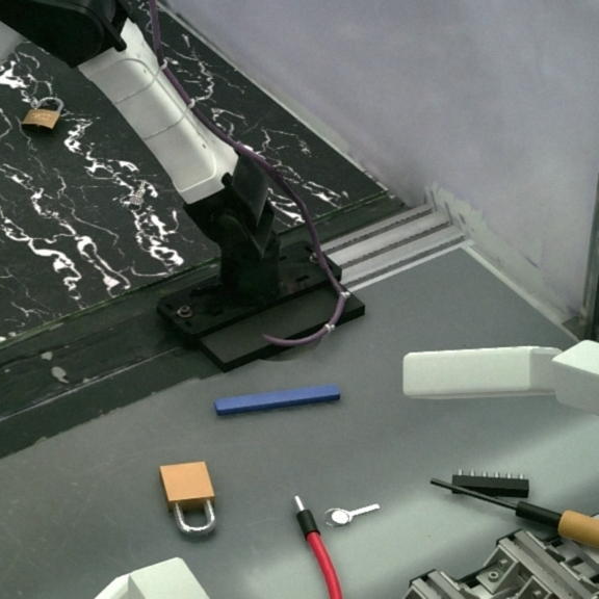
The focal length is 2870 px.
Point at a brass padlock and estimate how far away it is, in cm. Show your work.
Location: (175, 478)
Endpoints: (166, 504), (213, 492)
Apparent span = √((213 − 166)² + (504 − 492)²) = 49 px
Physical span ≈ 4.8 cm
Depth = focal length × physical span / apparent span = 2870 × 4.8 / 49 = 281.1 cm
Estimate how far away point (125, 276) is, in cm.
307.2
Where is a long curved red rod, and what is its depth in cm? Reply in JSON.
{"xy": [311, 528], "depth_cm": 274.0}
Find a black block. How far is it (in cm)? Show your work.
Location: (516, 489)
Endpoints: (452, 480), (529, 486)
Apparent span = √((529 − 452)² + (486 − 480)²) = 77 px
Physical span ≈ 7.5 cm
Depth = focal length × physical span / apparent span = 2870 × 7.5 / 77 = 279.5 cm
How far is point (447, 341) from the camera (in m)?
3.00
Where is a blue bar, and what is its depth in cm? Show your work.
Location: (261, 399)
Endpoints: (214, 408), (340, 391)
Apparent span = √((340 − 214)² + (408 − 391)²) = 127 px
Physical span ≈ 13.1 cm
Depth = focal length × physical span / apparent span = 2870 × 13.1 / 127 = 296.0 cm
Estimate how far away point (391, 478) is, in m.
2.83
